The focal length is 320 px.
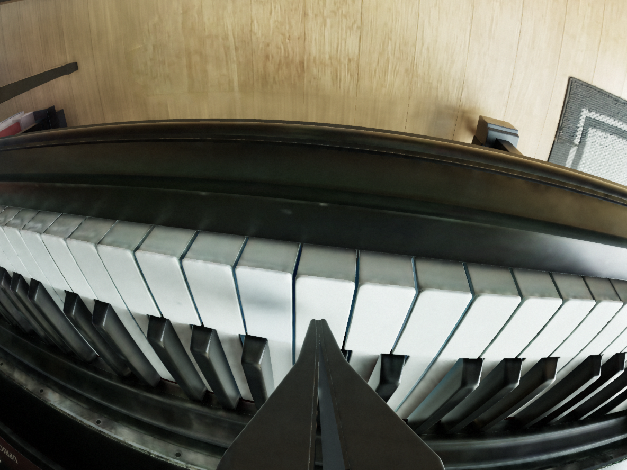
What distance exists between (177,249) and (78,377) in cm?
20.4

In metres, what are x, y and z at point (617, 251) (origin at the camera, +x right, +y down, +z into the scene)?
(0.150, 0.008, 0.106)

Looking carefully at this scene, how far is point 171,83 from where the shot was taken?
0.792m

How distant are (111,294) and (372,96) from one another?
77.3cm

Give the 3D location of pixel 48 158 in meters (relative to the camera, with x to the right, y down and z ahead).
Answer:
(-0.163, -0.048, 0.146)

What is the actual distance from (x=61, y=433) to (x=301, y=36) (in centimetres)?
86.1

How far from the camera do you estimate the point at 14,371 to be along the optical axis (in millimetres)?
196

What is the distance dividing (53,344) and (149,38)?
2.819ft

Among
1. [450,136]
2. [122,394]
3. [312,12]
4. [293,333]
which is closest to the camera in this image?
[293,333]

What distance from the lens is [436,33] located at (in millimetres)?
634

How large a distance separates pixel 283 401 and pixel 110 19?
43.00 inches

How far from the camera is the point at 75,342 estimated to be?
7.78 inches

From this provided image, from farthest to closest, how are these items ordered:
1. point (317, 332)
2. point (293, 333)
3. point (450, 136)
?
point (450, 136), point (293, 333), point (317, 332)

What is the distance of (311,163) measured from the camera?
133 millimetres

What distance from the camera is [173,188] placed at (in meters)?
0.121

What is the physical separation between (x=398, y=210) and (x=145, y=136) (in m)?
0.146

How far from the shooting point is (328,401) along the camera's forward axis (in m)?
0.085

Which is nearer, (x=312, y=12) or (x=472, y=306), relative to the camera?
(x=472, y=306)

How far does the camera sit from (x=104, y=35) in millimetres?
698

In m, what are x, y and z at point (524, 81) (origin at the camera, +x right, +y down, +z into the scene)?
(0.563, -0.408, 0.654)

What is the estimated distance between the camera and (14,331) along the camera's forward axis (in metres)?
0.217

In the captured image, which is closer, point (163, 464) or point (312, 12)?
point (163, 464)
